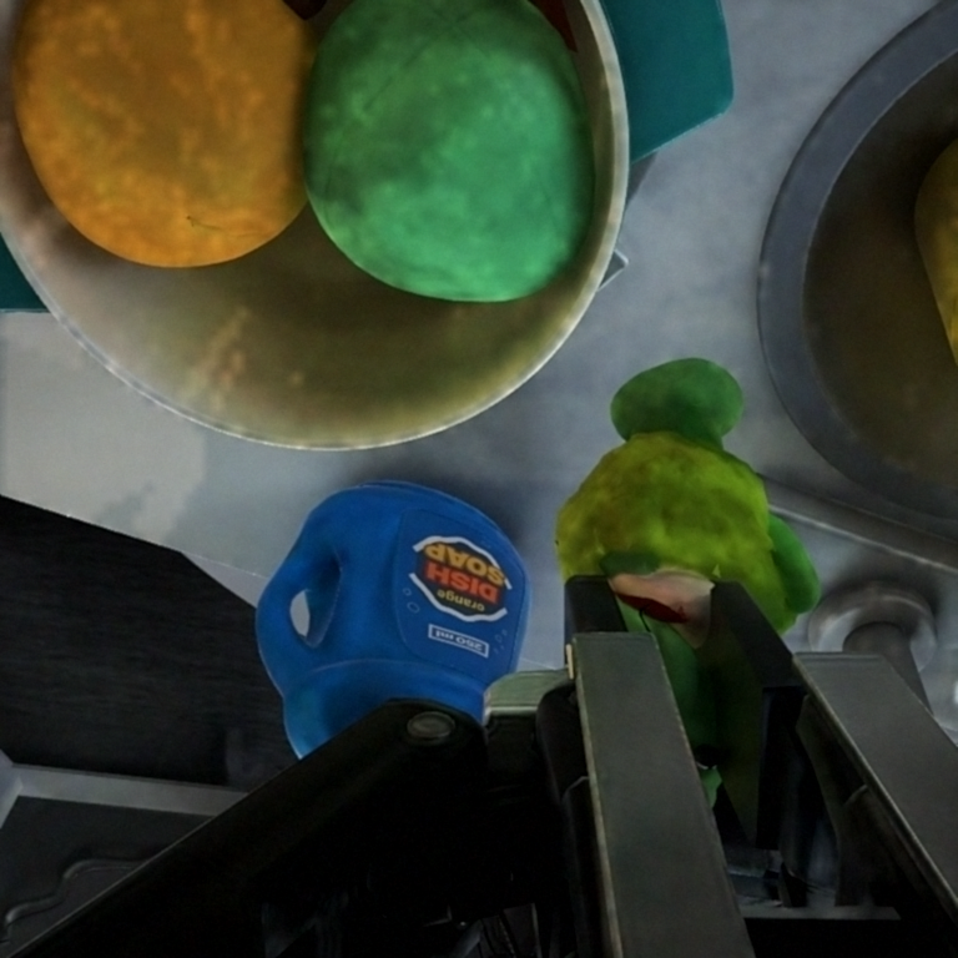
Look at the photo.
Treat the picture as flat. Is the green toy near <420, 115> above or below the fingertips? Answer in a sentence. In the picture, the green toy near <420, 115> is above the fingertips.
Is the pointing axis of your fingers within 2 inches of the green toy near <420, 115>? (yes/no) No.
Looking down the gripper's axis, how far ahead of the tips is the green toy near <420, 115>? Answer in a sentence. Along where the gripper points, the separation between its tips and the green toy near <420, 115> is 54 millimeters.
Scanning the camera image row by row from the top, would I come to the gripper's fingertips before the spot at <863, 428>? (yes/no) No.
